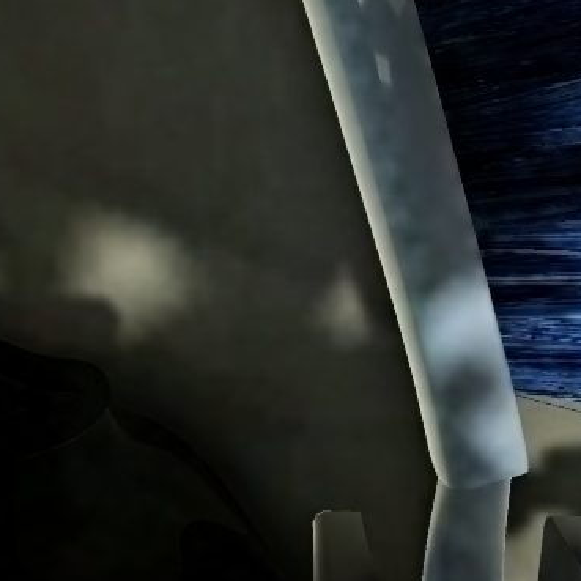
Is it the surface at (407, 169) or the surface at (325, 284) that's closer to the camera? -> The surface at (407, 169), it seems.
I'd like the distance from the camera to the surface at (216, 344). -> Close to 0.191 meters.
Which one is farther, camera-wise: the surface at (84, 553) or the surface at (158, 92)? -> The surface at (158, 92) is the farther one.
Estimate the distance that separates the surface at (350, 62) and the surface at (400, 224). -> 0.022 meters
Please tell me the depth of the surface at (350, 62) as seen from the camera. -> About 0.145 meters.
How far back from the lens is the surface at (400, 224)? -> That's 0.151 meters.
